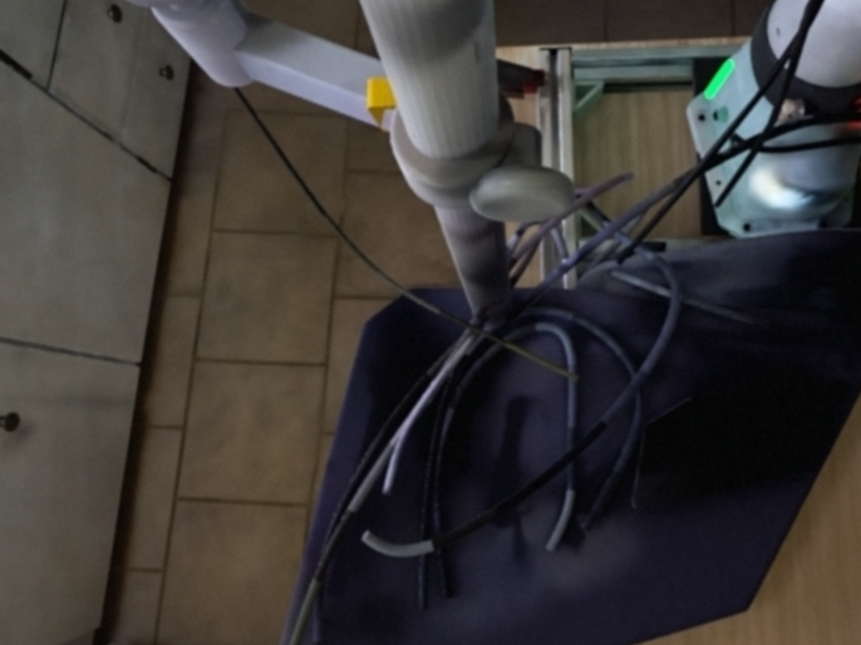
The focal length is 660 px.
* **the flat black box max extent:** 7.2 inches
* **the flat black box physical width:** 3.3 inches
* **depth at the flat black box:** 23.7 inches
